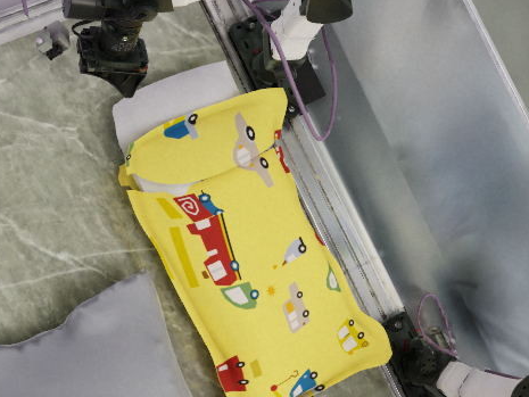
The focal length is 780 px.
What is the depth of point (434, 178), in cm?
152.1
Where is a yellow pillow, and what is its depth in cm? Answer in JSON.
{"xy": [308, 340], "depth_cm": 127.3}
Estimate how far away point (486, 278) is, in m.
1.520
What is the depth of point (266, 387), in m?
1.238
